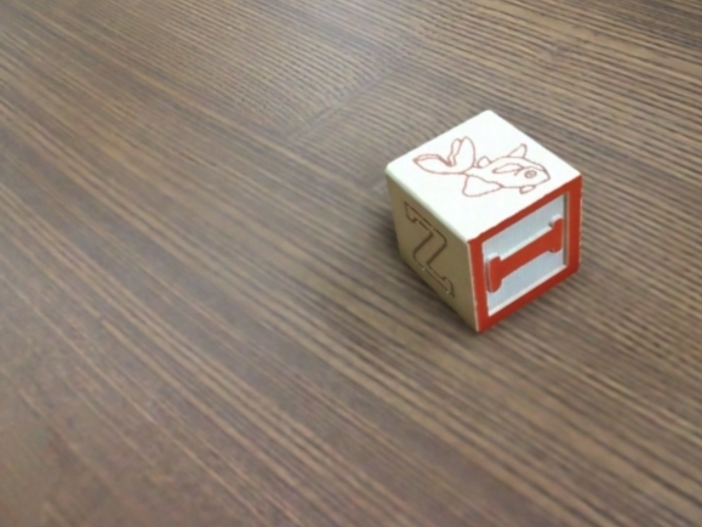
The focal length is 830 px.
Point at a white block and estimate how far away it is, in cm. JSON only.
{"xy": [494, 190], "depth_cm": 16.9}
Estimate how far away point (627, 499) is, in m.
0.151
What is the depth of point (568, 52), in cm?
25.2
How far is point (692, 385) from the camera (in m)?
0.165
